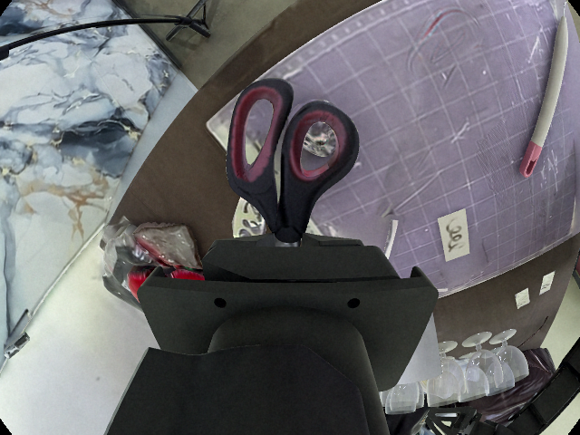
Quick one: how much further out is the black tripod located at x=188, y=18 than the clear bag located at x=157, y=238? Report lengths in cm. about 31.5 cm
is the clear plastic goblet located at x=513, y=364 closer than 11 cm to the camera no
Depth difference? the spot at pixel x=347, y=232 vs. the spot at pixel x=268, y=67. Report lengths in cm. about 7.8 cm
Given the spot at pixel x=214, y=284 and the spot at pixel x=116, y=43, return the one closer to the camera. the spot at pixel x=214, y=284
Could you figure out which of the spot at pixel x=436, y=99 and the spot at pixel x=526, y=255 is farther away? the spot at pixel x=526, y=255
camera to the spot at pixel x=347, y=176 distance pls
Report lengths in cm. about 19.7 cm
